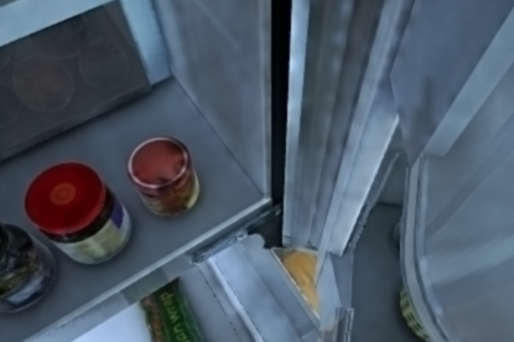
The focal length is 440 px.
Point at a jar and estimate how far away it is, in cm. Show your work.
Pixel: (148, 167)
Edge pixels: (146, 140), (182, 213)
Span in the image = √((182 - 146)² + (213 - 140)²) = 81 px
Real span ≈ 8.3 cm
Depth = focal length · real span / span in the image = 440 · 8.3 / 81 = 45.1 cm
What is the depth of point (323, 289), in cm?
34.8
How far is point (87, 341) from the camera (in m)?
0.582
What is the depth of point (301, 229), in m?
0.409
